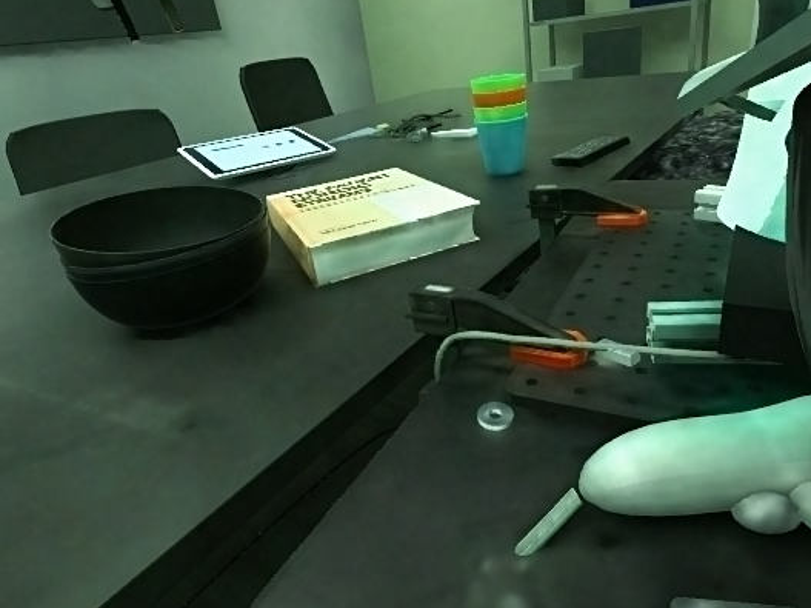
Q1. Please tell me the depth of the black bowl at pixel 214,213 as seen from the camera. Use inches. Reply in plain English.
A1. In this image, the depth of the black bowl at pixel 214,213 is roughly 21.9 inches.

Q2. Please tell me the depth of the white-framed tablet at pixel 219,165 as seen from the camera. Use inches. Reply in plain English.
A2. In this image, the depth of the white-framed tablet at pixel 219,165 is roughly 40.0 inches.

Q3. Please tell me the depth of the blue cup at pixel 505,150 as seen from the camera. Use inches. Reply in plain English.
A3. In this image, the depth of the blue cup at pixel 505,150 is roughly 30.7 inches.

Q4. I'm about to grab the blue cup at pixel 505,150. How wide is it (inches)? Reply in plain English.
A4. From the image, the width of the blue cup at pixel 505,150 is estimated at 2.5 inches.

